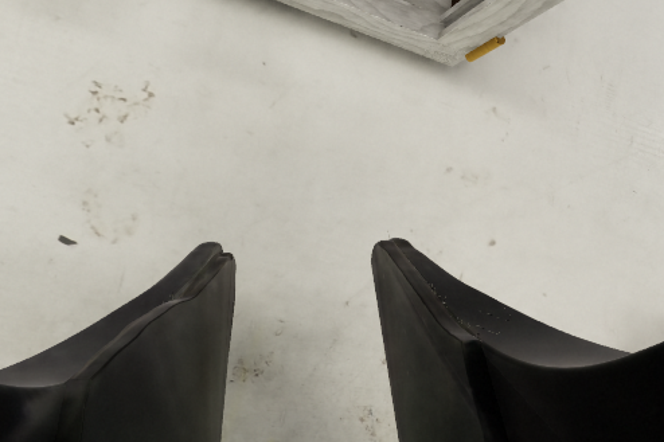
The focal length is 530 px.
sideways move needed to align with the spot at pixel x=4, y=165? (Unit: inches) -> Left 4.5 in.
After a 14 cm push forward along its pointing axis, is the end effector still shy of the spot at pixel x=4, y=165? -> No.
